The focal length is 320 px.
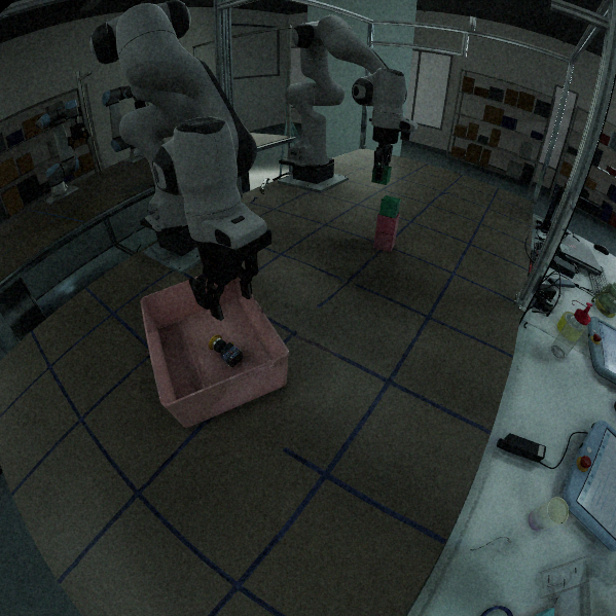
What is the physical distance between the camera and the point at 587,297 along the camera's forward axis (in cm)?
98.5

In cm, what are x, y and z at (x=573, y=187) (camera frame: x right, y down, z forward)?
(61.2, -30.7, 53.1)

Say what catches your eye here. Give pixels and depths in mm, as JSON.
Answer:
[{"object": "pendant", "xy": [608, 365], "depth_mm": 670}, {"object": "clear case", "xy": [558, 581], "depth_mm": 313}, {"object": "black adapter", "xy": [522, 448], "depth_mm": 533}]

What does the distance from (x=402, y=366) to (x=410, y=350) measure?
0.178 feet

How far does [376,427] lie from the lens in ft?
1.79

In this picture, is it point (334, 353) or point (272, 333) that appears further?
point (334, 353)

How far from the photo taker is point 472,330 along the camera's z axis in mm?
729

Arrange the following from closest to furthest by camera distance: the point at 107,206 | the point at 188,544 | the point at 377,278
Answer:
the point at 188,544
the point at 377,278
the point at 107,206

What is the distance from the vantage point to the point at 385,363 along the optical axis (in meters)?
0.66

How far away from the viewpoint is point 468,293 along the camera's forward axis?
839 mm

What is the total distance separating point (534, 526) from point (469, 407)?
301 mm

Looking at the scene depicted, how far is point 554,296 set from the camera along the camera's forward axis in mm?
977

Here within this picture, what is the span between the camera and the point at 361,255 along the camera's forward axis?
0.97 metres

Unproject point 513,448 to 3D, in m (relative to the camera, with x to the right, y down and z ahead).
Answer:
(0.447, 0.298, 0.542)

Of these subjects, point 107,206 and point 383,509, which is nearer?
point 383,509

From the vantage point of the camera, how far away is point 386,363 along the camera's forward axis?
65.8 centimetres

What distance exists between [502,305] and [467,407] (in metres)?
0.40

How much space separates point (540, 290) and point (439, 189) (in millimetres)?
799
